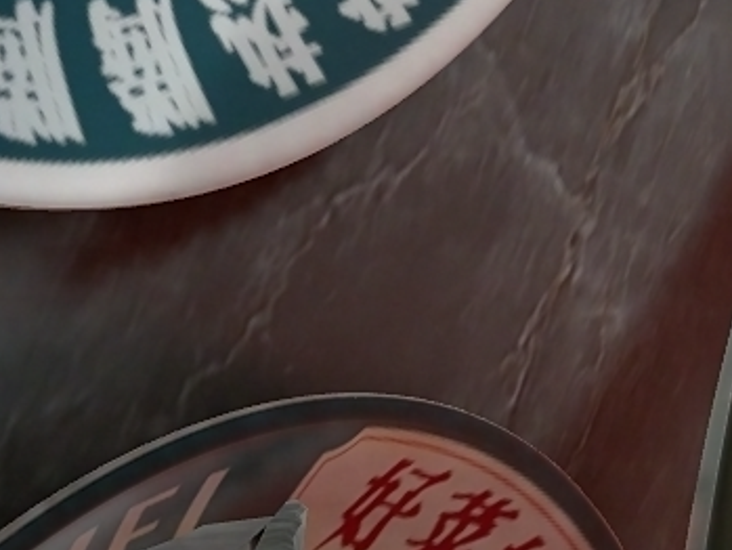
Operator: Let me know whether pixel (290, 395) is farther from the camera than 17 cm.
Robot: Yes
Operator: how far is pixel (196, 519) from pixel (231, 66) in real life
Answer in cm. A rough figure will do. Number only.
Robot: 4
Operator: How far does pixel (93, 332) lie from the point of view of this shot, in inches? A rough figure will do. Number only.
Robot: 9
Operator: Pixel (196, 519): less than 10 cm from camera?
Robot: No
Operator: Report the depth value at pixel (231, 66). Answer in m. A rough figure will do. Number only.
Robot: 0.22
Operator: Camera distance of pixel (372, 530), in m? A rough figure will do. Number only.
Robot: 0.26
